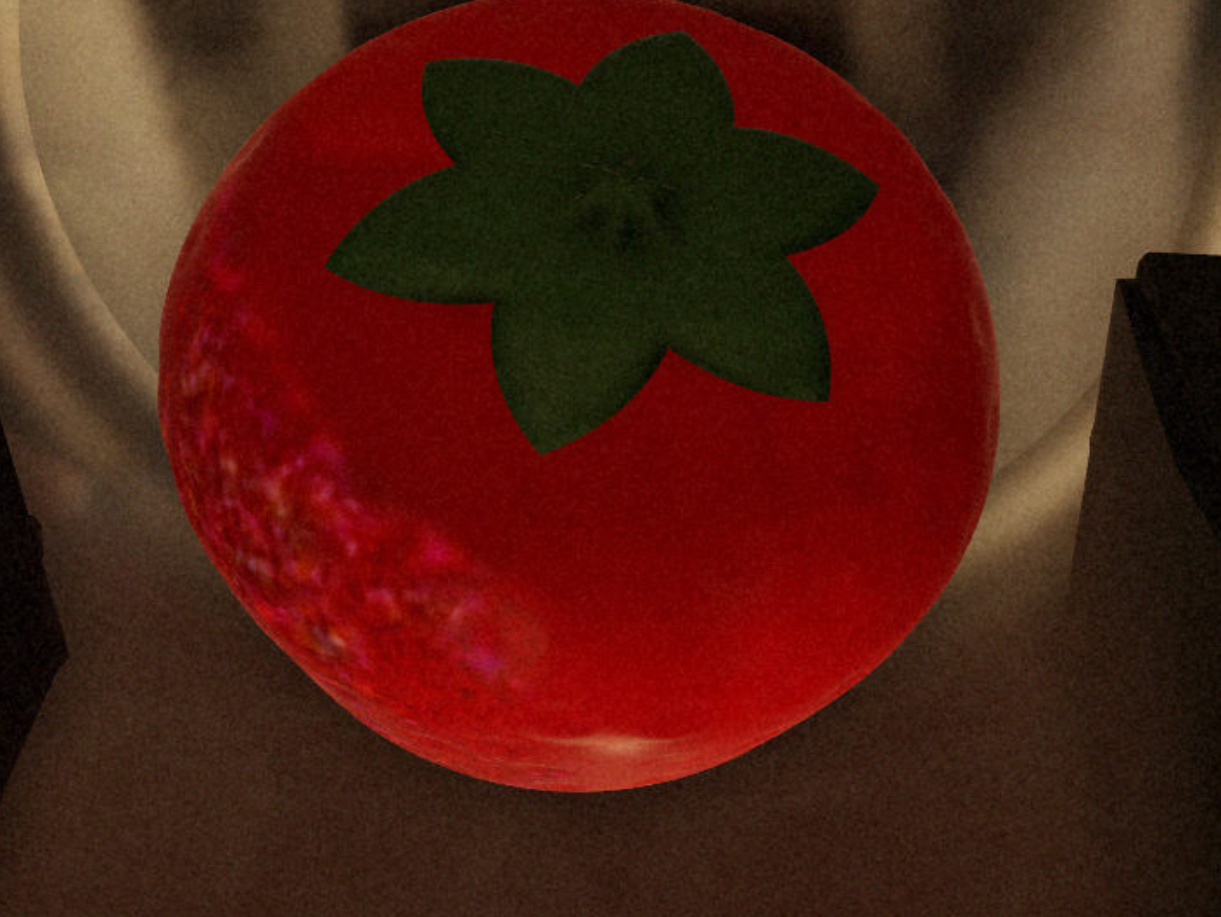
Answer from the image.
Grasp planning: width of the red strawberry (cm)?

3.8 cm

